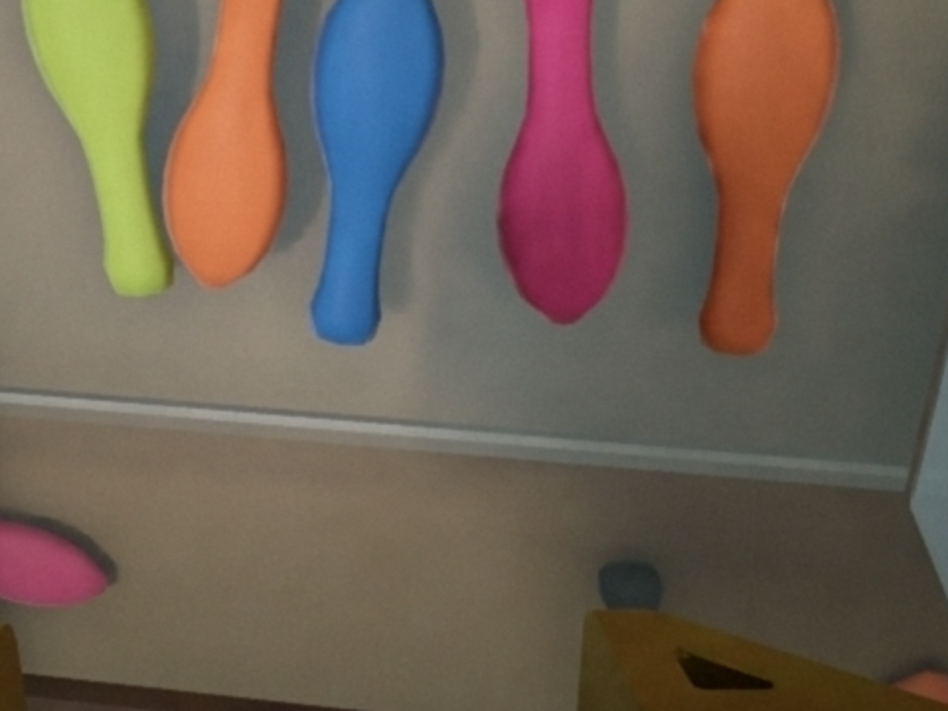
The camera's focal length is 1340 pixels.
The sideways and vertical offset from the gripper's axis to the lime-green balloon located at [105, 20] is 2 centimeters to the left and 2 centimeters up.
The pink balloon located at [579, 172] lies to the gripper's right.
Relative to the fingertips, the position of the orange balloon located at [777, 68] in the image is higher.
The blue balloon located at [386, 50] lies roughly 7 centimeters from the fingertips.
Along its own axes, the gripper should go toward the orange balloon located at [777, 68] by 5 centimeters to the right and 2 centimeters up.
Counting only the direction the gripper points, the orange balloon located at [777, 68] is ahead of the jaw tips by 6 centimeters.
